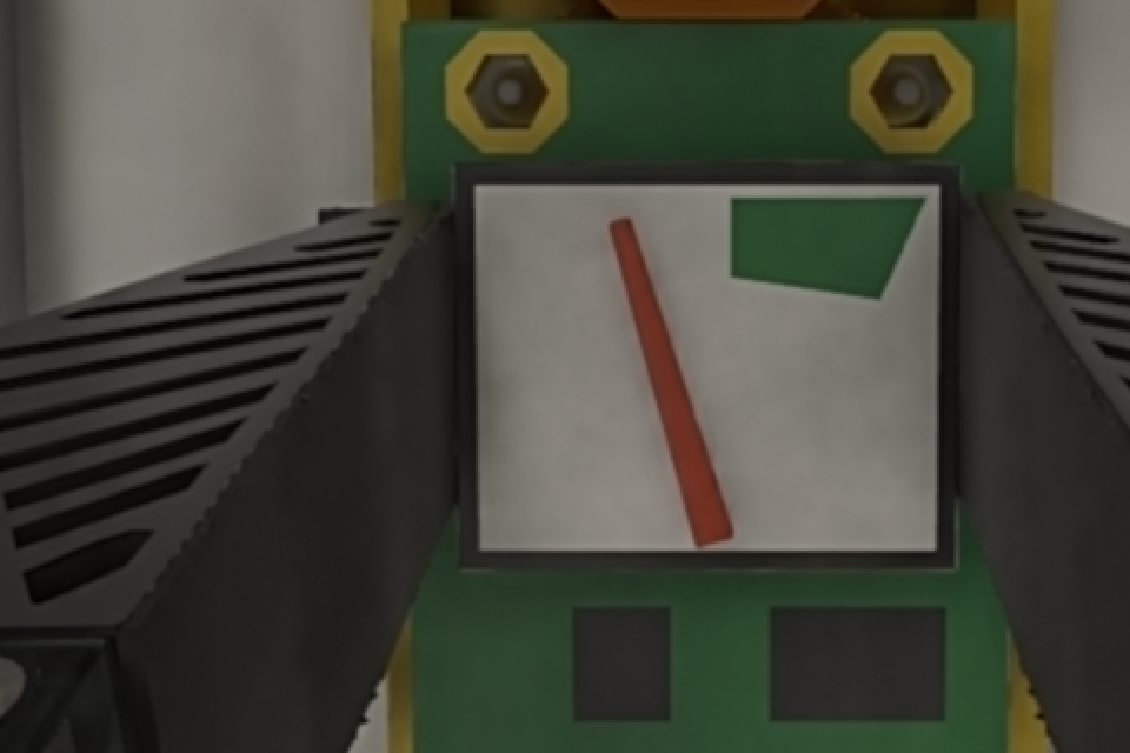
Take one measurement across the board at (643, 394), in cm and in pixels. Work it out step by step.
Real span ≈ 4.4 cm
Edges: (454, 394), (959, 394)
Span in pixels = 959 - 454 = 505 px
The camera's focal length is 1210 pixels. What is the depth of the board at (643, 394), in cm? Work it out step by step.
Depth = focal length · real span / span in pixels = 1210 · 4.4 / 505 = 10.5 cm
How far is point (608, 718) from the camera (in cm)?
12.4
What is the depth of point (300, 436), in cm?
7.0
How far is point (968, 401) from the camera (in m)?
0.104
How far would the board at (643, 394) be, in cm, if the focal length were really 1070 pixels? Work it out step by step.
Depth = focal length · real span / span in pixels = 1070 · 4.4 / 505 = 9.3 cm
